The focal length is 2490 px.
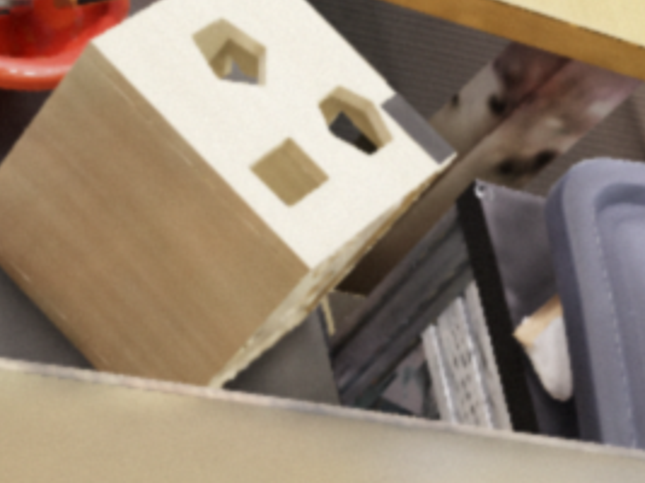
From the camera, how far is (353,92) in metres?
1.18

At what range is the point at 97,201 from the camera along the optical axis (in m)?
1.14

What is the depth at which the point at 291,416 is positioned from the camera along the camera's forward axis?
2.127ft

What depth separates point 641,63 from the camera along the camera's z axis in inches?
62.03

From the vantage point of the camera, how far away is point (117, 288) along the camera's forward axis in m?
1.15

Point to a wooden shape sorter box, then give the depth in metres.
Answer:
[177, 228], 1.116 metres
